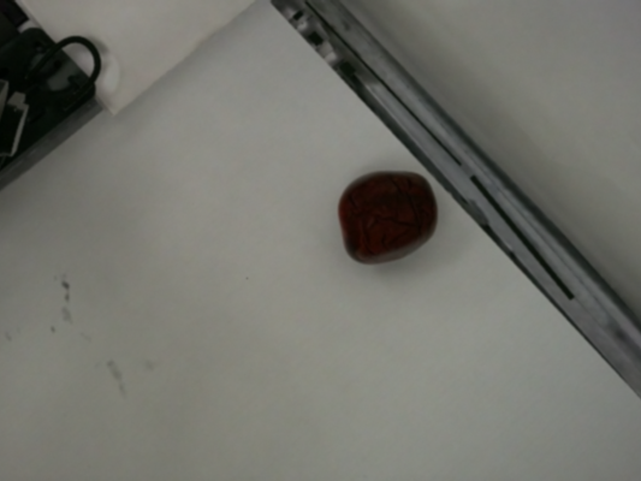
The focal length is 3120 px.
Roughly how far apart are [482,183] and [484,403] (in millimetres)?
186

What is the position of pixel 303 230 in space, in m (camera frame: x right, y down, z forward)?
(-0.012, -0.007, 2.177)

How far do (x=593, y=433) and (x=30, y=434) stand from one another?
0.39 meters

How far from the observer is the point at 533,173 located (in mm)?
2210

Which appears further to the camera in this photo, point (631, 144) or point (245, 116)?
point (245, 116)

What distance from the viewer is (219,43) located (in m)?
2.21

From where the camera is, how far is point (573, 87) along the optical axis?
205.4 centimetres

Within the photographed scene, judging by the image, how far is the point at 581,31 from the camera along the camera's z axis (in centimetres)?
198.5

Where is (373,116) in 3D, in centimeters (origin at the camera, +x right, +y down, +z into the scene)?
(3.8, -8.8, 220.9)

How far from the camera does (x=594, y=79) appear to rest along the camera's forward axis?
2.02 meters

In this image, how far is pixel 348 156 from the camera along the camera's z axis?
219.8 cm

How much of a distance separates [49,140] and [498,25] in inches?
13.20

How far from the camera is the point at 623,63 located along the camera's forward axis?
1.97 meters

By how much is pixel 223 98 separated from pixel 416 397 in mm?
254

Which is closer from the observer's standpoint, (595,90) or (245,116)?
(595,90)

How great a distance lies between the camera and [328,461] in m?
2.13
